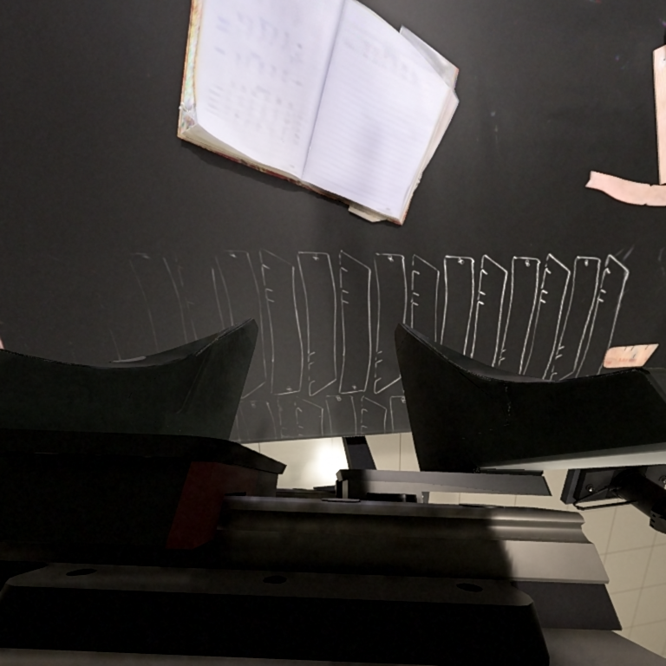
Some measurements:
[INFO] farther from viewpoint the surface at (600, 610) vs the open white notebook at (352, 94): open white notebook at (352, 94)
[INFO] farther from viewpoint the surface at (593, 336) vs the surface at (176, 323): surface at (593, 336)
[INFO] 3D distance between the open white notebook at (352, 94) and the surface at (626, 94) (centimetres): 40.6
